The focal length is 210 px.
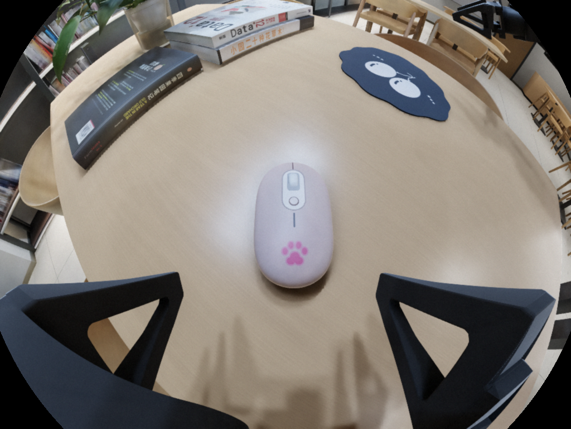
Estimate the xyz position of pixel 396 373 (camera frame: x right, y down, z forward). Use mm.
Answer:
(97, 138, 130)

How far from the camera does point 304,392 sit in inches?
5.04

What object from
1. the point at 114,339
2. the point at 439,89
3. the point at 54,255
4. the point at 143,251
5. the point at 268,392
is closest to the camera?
the point at 268,392

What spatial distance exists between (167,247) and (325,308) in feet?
0.483

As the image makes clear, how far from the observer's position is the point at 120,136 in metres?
0.226

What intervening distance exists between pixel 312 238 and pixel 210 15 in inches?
19.14

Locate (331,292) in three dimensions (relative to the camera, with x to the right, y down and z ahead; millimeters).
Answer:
(37, 62, 159)

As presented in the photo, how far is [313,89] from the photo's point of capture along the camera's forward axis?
0.818ft

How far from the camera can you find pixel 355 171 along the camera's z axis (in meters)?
0.200

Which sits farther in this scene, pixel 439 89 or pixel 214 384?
pixel 439 89

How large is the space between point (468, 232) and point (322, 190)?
0.181 meters

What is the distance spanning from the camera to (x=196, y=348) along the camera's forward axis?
140 millimetres

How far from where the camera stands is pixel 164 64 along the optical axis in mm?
243

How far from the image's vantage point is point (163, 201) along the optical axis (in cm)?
18.8

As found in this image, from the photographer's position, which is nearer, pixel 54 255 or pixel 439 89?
pixel 439 89

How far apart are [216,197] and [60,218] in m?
1.843

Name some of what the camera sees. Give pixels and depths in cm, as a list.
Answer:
- white book (254, 37): 27.7 cm
- pink computer mouse (296, 189): 16.2 cm
- black book (93, 131): 19.5 cm

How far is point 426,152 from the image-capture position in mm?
214
